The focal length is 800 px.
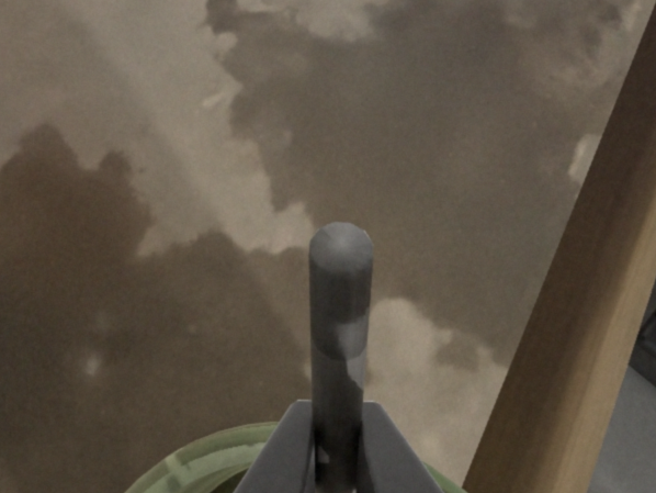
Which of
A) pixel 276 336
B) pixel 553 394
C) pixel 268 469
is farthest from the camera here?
pixel 553 394

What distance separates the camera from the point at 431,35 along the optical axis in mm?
488

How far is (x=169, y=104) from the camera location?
0.465 metres

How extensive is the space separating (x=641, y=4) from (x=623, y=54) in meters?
0.038

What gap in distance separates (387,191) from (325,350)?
0.375 meters

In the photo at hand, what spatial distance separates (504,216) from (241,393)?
178mm

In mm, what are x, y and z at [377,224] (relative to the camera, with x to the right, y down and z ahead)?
(28, -12, 453)

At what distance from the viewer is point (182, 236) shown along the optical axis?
443 mm

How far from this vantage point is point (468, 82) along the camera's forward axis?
1.578 ft

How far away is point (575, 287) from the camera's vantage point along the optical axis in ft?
1.604

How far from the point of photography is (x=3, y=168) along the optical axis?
448mm

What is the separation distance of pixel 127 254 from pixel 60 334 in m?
0.055

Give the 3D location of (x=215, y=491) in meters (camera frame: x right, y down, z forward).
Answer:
(-0.055, 0.119, 0.390)

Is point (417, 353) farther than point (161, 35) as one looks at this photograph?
No

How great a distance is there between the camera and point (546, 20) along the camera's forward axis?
1.628 feet

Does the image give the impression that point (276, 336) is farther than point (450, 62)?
No

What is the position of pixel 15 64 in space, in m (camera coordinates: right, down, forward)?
(-0.182, -0.106, 0.466)

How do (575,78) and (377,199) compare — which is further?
(575,78)

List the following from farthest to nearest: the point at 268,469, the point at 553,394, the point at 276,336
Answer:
1. the point at 553,394
2. the point at 276,336
3. the point at 268,469

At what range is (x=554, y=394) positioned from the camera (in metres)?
0.469

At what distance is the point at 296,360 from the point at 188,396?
0.197 ft

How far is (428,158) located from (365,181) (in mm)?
40

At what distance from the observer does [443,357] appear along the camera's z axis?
0.434 meters
